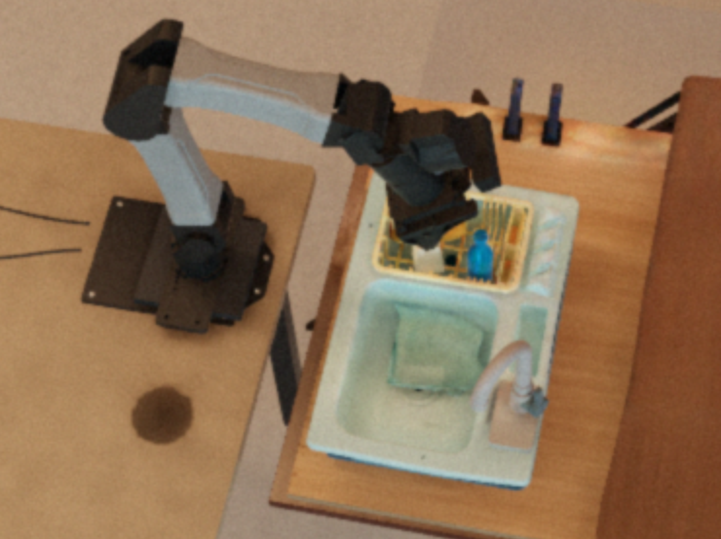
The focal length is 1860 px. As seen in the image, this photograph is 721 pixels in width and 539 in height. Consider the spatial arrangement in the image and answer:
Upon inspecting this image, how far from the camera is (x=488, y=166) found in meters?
2.09

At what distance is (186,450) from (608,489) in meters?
0.52

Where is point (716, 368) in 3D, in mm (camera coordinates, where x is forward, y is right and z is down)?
(2161, 411, 115)

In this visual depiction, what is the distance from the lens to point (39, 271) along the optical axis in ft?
7.93

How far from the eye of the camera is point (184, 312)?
2.35 metres

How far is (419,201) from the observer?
2.14 m

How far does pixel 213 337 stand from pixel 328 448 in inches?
10.93

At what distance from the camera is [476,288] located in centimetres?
224.4

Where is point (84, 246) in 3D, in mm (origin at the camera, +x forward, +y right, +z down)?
(2431, -359, -31)

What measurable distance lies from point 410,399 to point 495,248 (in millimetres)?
214

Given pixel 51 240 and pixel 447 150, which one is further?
pixel 51 240

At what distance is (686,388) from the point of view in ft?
7.06

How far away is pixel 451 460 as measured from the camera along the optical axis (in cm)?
213.6

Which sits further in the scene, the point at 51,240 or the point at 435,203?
the point at 51,240

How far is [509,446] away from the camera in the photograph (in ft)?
6.99

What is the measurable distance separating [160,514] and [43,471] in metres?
0.16

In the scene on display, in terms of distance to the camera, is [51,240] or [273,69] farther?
[51,240]
